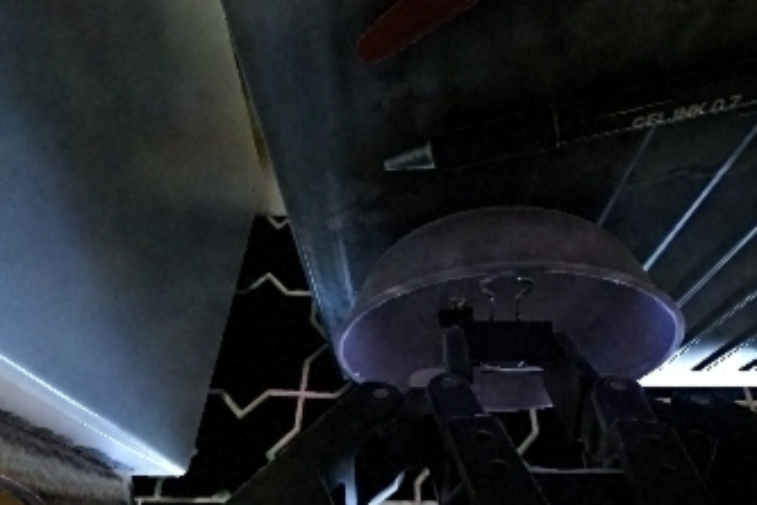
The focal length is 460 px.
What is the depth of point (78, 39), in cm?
17.6
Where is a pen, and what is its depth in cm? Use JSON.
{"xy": [733, 83], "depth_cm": 10.7}
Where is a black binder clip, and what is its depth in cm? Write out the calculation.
Location: (503, 340)
Opposite edges: (459, 323), (551, 323)
Span in the image = 551 − 459 = 92 px
True span ≈ 3.2 cm
Distance = focal length × true span / span in the image = 460 × 3.2 / 92 = 16.0 cm
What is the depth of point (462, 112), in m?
0.125
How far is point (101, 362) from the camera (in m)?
0.205
